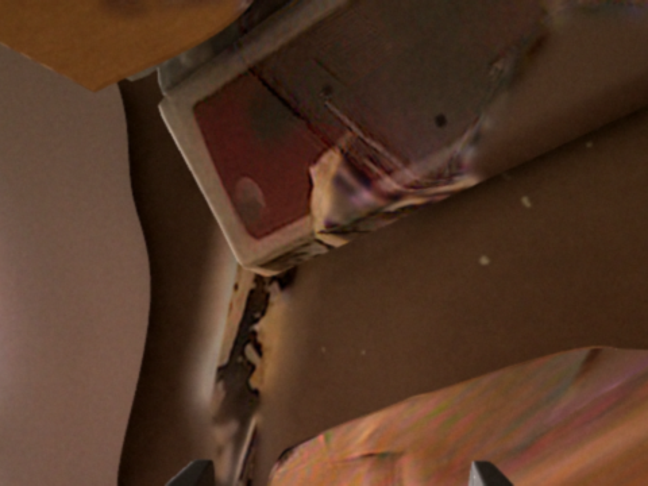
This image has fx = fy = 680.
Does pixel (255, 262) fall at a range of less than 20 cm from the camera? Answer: no
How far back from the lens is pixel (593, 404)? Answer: 19.0 cm or so.
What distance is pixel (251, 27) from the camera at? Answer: Close to 34.5 cm.
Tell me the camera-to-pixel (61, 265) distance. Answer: Looks like 35.6 cm.
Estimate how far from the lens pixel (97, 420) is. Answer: 37.1 cm.
